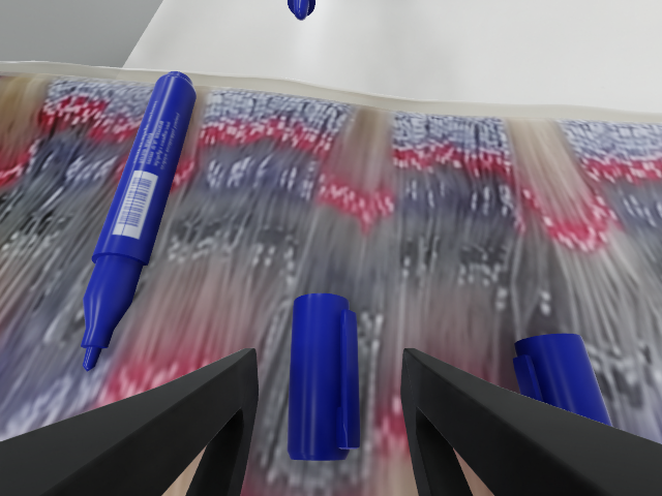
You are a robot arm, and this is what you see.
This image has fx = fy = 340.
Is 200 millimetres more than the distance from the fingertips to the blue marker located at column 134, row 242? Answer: yes
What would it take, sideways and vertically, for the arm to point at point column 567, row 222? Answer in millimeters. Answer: right 87, then up 28
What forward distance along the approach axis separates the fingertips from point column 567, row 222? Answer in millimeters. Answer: 50
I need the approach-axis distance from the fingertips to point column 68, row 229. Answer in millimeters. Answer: 42
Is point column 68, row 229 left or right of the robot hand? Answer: left
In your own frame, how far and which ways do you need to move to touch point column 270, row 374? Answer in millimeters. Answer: left 17, then down 7, then forward 9
